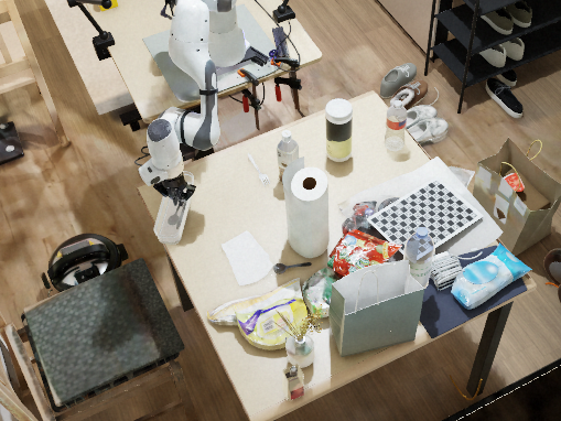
[request] Give me the depth of the paper shopping bag seen at <369, 303>.
[reply] 7.3 feet or so.
[request] Estimate the distance from the camera to the shoe rack seen at <461, 21>.
[reply] It's 11.8 feet away.
[request] Guess how far the surface at <211, 146> is from the lens.
[reply] It's about 7.6 feet away.
[request] What's the front-to-back distance from the surface at <430, 205> to the surface at <467, 402>, relative to the camera?
[reply] Just about 1.5 feet.
